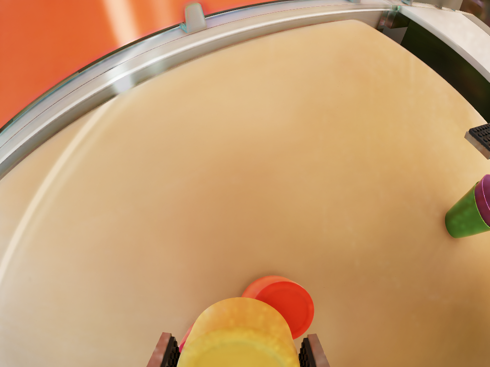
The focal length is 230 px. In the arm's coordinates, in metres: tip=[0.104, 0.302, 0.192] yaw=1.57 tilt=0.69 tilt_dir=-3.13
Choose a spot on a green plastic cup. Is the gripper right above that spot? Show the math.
Green plastic cup: at (467, 215)
Where the gripper would land: (243, 319)
Gap right in the image ≈ 0.320 m
Gap up in the image ≈ 0.091 m
Image right, in the arm's axes = (cos(yaw), sin(yaw)) = (cos(1.57), sin(1.57)) = (0.001, 1.000)
Image up, in the arm's axes = (-sin(yaw), cos(yaw)) = (-1.000, 0.001)
Move = gap right · image right + gap up · image up = 0.320 · (0.001, 1.000) + 0.091 · (-1.000, 0.001) = (-0.091, 0.320) m
New position = tip + move = (0.104, 0.302) + (-0.091, 0.320) = (0.013, 0.622) m
Distance to move = √((-0.091)² + 0.320²) = 0.333 m
Lined up (within 0.02 m)? 0.333 ≥ 0.02, so no
